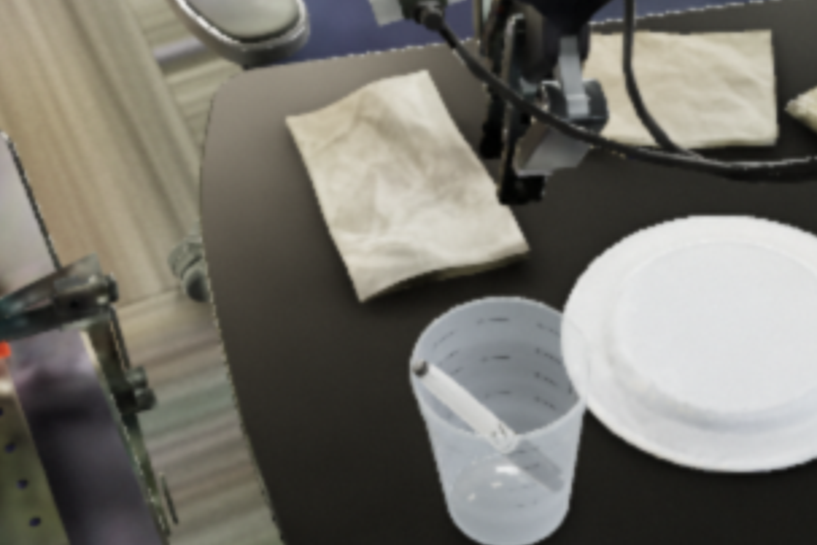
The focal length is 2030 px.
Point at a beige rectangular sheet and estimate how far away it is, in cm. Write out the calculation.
Position in the image: (392, 222)
Edges: (326, 221), (477, 159)
Apparent size = √((477 - 326)² + (221 - 159)²) = 163 px
Actual size ≈ 10.4 cm
Distance = focal length · actual size / apparent size = 2030 · 10.4 / 163 = 129.5 cm
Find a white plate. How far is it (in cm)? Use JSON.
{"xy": [794, 330], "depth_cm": 115.5}
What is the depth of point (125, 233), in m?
2.239
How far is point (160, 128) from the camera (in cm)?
235.2
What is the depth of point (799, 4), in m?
1.368
